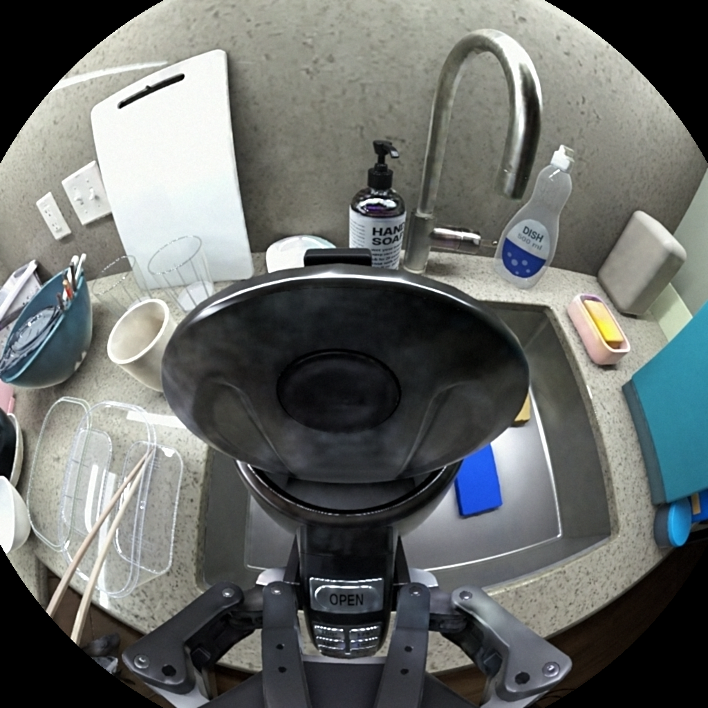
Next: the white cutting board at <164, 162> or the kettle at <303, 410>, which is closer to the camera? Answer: kettle
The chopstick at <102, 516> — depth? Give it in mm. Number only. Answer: 160
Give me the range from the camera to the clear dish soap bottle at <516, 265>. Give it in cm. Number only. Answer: 39.7
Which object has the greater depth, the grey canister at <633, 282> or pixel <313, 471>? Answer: grey canister at <633, 282>
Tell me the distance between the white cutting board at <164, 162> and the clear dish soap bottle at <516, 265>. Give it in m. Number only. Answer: 0.578
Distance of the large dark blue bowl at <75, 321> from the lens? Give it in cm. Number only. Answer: 27.3
